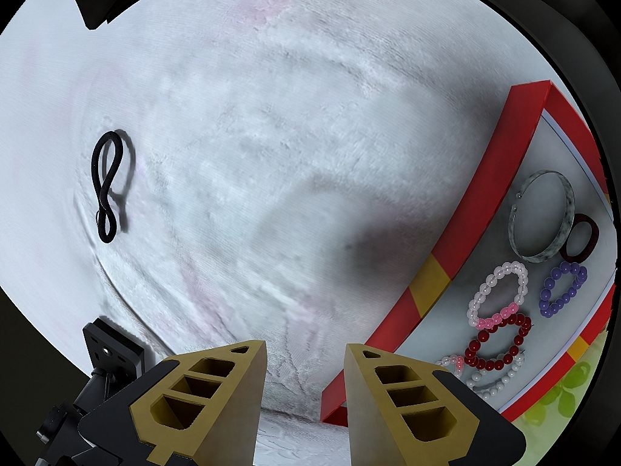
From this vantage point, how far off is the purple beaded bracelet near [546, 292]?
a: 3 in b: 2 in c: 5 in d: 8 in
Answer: c
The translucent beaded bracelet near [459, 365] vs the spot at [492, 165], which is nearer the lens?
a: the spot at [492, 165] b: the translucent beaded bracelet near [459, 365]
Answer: a
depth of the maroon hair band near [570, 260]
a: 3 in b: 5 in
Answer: b
